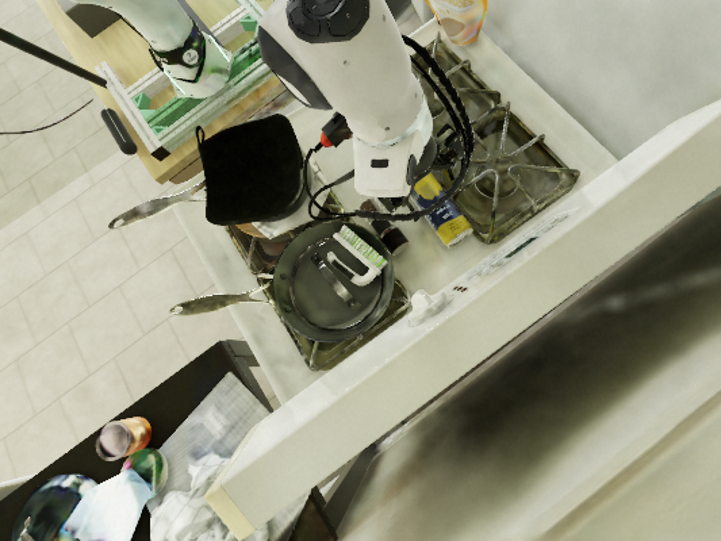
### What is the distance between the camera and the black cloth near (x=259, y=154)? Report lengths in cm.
60.3

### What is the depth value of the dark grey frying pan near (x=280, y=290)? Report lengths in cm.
60.6

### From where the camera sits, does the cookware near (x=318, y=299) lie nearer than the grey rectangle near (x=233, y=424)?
Yes.

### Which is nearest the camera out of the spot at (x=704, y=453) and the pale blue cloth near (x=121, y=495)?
spot at (x=704, y=453)

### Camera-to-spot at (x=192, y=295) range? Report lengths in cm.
172.8

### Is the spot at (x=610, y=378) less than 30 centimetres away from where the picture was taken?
No.

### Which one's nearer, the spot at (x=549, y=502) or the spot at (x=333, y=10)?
spot at (x=333, y=10)

